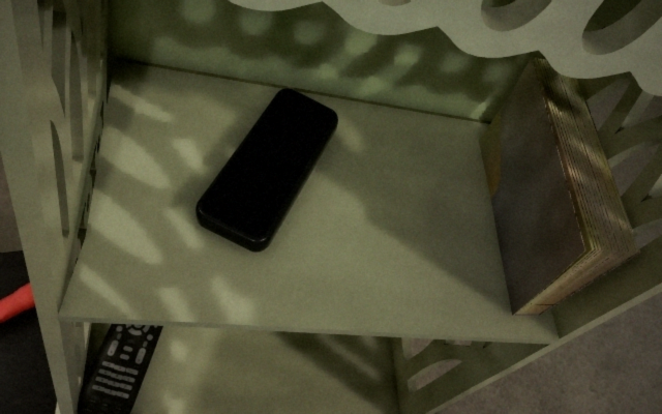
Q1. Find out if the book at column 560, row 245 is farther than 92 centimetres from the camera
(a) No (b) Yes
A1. a

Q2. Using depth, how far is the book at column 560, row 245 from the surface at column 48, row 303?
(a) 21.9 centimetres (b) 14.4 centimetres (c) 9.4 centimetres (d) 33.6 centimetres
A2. d

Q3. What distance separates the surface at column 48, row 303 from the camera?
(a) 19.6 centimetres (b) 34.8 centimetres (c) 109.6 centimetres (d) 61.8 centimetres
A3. b

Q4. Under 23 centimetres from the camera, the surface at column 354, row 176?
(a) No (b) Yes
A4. a

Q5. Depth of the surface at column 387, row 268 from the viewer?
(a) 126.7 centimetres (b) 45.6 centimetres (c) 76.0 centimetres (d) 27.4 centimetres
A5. b

